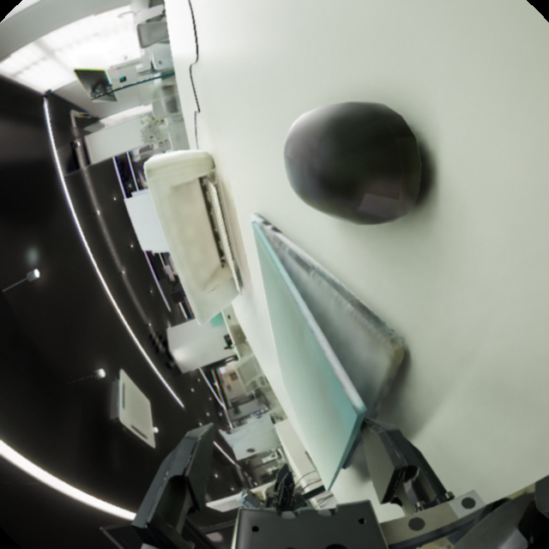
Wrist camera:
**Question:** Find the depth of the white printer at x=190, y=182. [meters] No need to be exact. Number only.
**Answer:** 0.53

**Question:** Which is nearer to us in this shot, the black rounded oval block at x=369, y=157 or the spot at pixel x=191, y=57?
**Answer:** black rounded oval block at x=369, y=157

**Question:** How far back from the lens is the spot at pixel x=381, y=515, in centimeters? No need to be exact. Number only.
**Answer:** 25

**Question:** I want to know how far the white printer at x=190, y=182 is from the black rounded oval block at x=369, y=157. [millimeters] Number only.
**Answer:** 526

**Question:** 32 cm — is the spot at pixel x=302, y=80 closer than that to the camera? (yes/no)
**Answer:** yes

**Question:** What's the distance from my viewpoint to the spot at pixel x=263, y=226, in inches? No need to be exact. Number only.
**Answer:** 12

